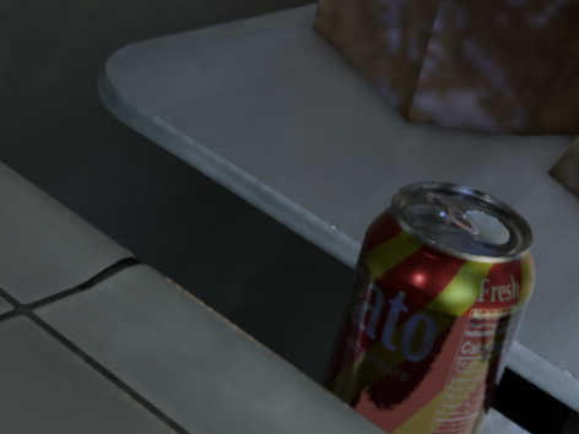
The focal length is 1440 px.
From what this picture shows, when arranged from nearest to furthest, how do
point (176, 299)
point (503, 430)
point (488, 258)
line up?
point (176, 299), point (488, 258), point (503, 430)

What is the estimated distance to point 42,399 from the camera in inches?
16.57

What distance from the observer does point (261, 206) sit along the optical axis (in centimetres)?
99.9

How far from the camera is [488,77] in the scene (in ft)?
3.718

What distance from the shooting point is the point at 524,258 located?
0.528 m

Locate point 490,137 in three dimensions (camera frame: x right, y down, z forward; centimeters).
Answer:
(15.9, -6.3, 114.5)

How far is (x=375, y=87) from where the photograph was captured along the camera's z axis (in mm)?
1179

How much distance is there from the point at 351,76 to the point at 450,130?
103 mm

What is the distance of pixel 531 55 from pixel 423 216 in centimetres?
63.2

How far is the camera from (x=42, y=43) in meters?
1.086

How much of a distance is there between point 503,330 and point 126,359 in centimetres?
15.2

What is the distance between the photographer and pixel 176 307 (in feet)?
1.546

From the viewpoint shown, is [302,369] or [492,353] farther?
[302,369]

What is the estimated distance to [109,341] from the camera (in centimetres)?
45.2

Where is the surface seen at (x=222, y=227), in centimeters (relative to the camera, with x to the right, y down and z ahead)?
(-6.4, 1.0, 139.4)

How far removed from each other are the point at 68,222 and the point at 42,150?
25.77 inches

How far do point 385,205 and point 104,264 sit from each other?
537mm

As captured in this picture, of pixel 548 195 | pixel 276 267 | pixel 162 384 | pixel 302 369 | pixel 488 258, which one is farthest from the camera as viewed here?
pixel 302 369

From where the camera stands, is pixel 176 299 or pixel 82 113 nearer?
pixel 176 299

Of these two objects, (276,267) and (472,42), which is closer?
(472,42)

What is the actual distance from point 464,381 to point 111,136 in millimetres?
713

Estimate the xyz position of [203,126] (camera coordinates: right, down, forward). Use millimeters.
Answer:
(-63, -65, 1051)

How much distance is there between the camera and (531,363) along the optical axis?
2.894 feet
